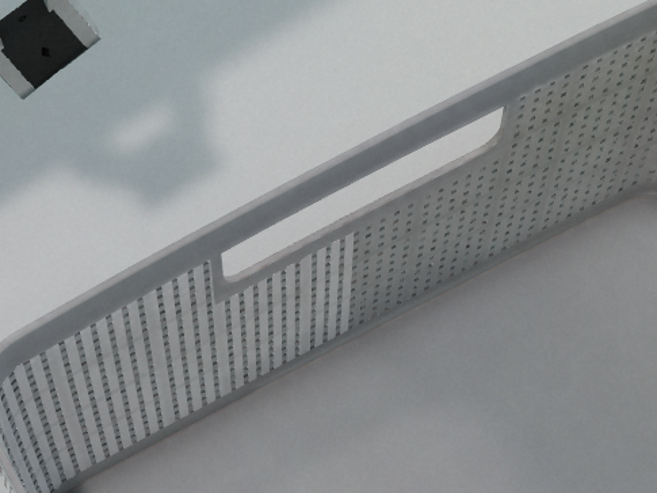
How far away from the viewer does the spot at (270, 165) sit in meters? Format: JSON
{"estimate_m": 1.040}
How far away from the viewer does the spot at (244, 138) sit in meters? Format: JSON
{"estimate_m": 1.044}
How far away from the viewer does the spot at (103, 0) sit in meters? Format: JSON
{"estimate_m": 1.063}
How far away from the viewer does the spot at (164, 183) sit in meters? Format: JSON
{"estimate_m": 1.033}
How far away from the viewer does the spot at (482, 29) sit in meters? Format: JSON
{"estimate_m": 1.071}
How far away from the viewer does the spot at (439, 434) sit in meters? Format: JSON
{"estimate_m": 0.996}
